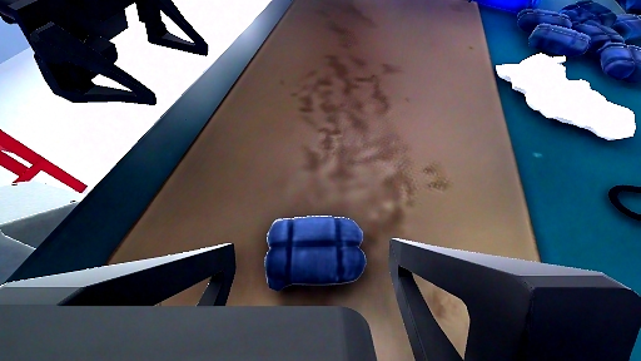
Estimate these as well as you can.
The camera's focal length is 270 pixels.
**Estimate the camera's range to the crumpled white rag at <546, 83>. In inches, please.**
8.6 inches, roughly.

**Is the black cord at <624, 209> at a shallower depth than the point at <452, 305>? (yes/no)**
no

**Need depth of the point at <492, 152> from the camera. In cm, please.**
It's about 18.7 centimetres away.

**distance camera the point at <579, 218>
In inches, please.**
About 6.4 inches.

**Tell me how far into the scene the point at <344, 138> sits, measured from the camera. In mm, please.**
The depth is 195 millimetres.

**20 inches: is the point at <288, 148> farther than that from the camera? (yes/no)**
no

